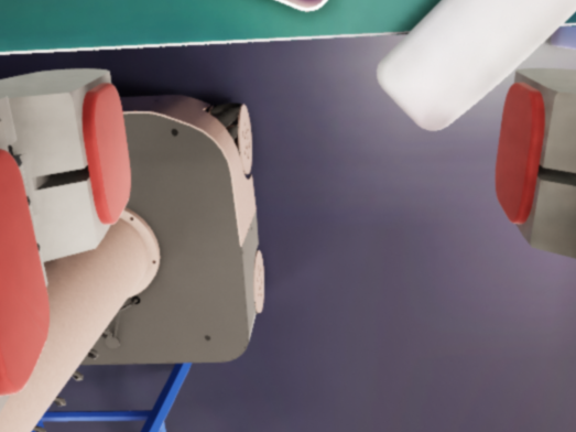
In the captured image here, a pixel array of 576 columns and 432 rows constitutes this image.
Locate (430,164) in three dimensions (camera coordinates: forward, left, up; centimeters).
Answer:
(111.0, -30.6, 11.0)

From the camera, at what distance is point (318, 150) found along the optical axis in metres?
1.120

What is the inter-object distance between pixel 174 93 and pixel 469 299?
81.0cm

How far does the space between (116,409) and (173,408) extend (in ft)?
0.508

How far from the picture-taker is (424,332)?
4.128ft

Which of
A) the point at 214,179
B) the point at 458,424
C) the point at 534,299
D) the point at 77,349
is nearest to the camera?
the point at 77,349

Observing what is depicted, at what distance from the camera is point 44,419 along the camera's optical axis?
1.212 metres

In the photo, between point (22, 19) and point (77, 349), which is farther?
point (77, 349)

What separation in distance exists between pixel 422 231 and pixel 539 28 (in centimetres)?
91.4

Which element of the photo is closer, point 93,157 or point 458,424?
point 93,157

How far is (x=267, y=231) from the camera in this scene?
1198 mm

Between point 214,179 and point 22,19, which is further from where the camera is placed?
point 214,179

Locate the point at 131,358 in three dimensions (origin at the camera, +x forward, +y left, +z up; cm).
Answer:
(105.4, 30.7, -28.2)

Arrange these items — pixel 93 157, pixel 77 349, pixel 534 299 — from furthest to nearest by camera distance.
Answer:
1. pixel 534 299
2. pixel 77 349
3. pixel 93 157

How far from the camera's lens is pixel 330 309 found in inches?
49.45

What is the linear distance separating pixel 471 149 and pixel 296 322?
57.3cm

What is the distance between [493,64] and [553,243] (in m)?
0.206

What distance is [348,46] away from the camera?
1.040 metres

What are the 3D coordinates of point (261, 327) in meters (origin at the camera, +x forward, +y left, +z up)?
(1.291, 0.062, -0.274)

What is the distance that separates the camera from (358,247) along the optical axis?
1193 mm

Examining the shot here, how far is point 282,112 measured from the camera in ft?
3.603

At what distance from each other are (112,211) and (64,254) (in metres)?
0.015

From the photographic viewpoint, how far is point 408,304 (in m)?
1.235
